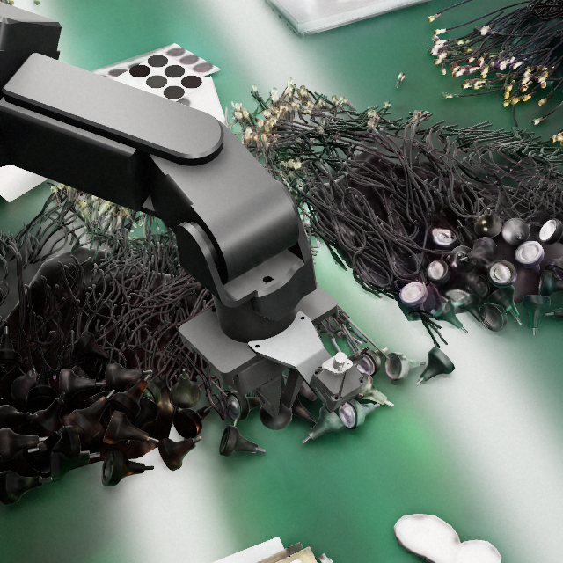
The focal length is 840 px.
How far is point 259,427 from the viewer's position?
74.9 centimetres

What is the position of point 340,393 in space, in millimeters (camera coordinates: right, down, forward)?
(38, 71, 531)

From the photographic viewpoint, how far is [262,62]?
3.606 ft

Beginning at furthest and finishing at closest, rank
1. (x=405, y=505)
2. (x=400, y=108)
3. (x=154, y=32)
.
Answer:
(x=154, y=32)
(x=400, y=108)
(x=405, y=505)

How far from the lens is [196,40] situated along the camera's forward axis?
1127 millimetres

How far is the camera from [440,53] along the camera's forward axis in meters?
1.12

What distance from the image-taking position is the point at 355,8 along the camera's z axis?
3.773ft

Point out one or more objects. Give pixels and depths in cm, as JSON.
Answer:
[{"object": "dark funnel-shaped housing", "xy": [228, 440], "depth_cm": 71.0}, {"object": "crumpled white cloth", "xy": [408, 534], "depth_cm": 67.9}, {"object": "dark flared cone", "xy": [439, 360], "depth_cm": 77.8}]

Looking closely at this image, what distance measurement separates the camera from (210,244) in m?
0.53

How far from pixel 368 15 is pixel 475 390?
61.5 cm

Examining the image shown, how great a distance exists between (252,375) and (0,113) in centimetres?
24.5

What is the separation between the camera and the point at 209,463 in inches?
28.51

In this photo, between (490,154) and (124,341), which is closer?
(124,341)

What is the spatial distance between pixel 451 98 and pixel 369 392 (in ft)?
1.55

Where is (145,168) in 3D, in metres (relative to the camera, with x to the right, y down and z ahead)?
(-0.093, -0.078, 0.575)

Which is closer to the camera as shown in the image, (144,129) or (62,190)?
(144,129)

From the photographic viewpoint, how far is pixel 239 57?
1.10 meters

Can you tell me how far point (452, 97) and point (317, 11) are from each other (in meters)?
0.23
